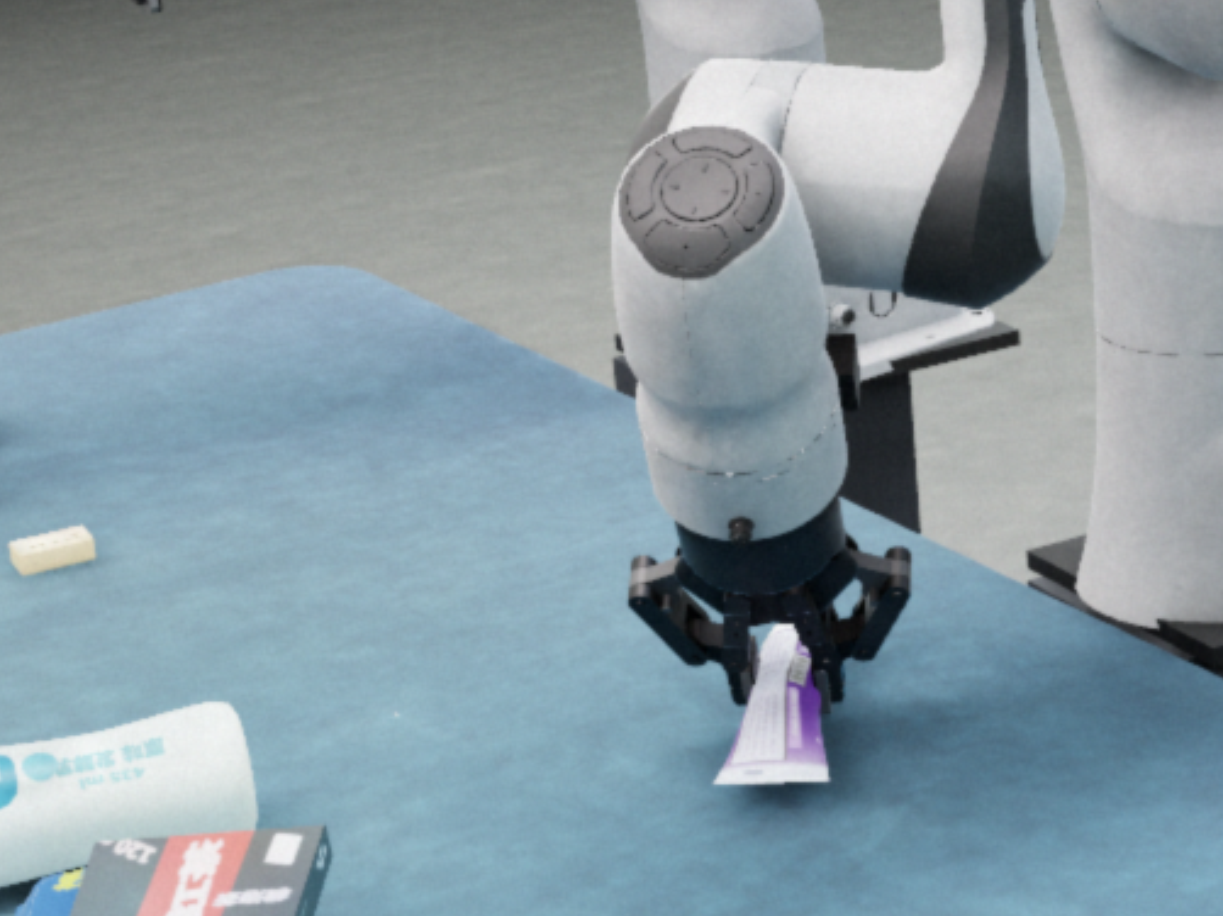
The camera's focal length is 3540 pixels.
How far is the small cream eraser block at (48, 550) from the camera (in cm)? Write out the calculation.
Actual span ≈ 4.7 cm
Edges: (12, 559), (94, 540)
Span in the image = √((94 − 12)² + (559 − 540)²) = 84 px
Depth = focal length × actual span / span in the image = 3540 × 4.7 / 84 = 198.1 cm
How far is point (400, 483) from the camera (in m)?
2.085
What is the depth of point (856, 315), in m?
2.208
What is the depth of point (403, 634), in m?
1.858
